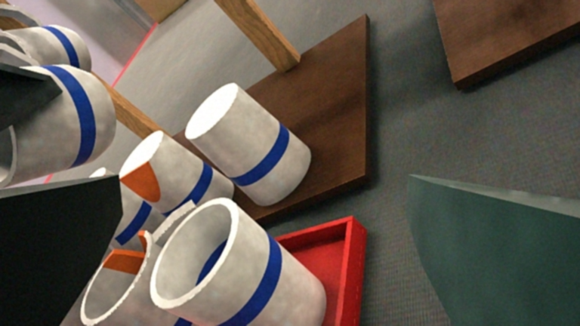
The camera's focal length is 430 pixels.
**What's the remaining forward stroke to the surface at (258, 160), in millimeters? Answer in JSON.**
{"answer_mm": 153}

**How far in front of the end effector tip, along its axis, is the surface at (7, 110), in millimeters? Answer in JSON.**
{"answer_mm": 69}

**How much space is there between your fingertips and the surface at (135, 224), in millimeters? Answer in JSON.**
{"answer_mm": 262}

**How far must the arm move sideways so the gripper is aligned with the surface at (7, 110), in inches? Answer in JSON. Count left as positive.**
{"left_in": 4.0}

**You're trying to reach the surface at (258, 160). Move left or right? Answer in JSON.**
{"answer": "left"}

